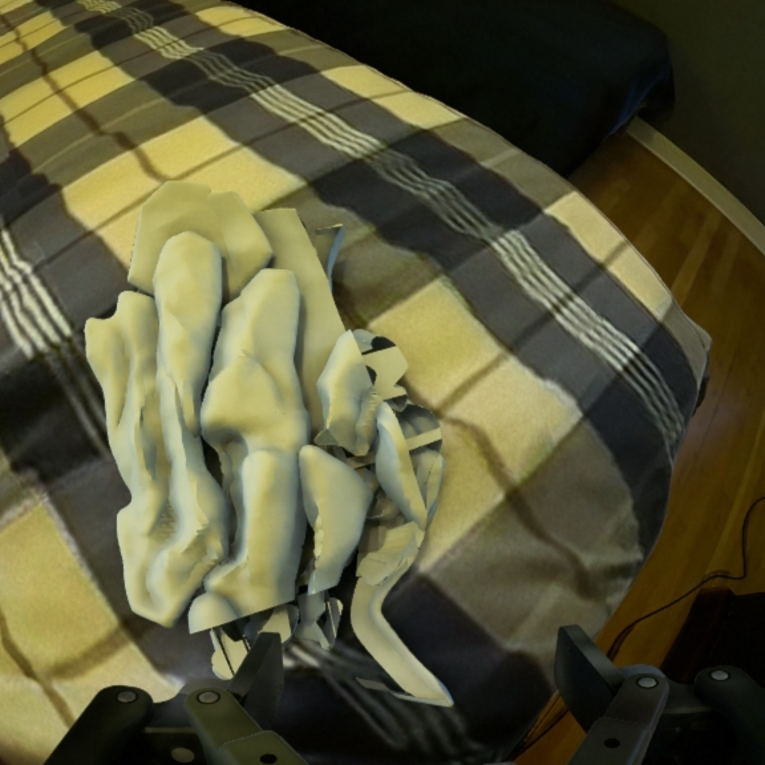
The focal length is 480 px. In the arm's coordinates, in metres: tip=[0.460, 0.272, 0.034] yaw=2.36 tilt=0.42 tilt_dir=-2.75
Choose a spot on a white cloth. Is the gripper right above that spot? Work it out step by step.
White cloth: at (187, 368)
Spot straight below the gripper: (376, 622)
Offset right in the image ≈ -0.102 m
Offset up in the image ≈ 0.116 m
Image right, in the arm's axes = (cos(yaw), sin(yaw)) = (cos(2.36), sin(2.36)) = (-0.710, 0.704)
Image up, in the arm's axes = (-sin(yaw), cos(yaw)) = (-0.704, -0.710)
Move = offset right · image right + offset up · image up = -0.102 · (-0.710, 0.704) + 0.116 · (-0.704, -0.710) = (-0.009, -0.154) m
Goal = tip + move = (0.460, 0.272) + (-0.009, -0.154) = (0.451, 0.118) m
Distance to move = √((-0.009)² + (-0.154)²) = 0.154 m
Lined up (within 0.02 m)? 0.154 ≥ 0.02, so no
